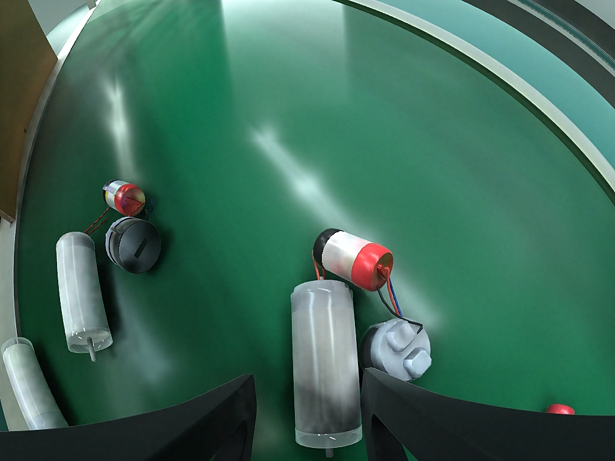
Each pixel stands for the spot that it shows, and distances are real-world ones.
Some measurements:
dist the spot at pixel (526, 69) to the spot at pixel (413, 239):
12.0 inches
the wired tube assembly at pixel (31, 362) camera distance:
2.7 inches
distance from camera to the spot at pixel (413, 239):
4.3 inches
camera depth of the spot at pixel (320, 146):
5.3 inches
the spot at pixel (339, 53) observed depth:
7.5 inches
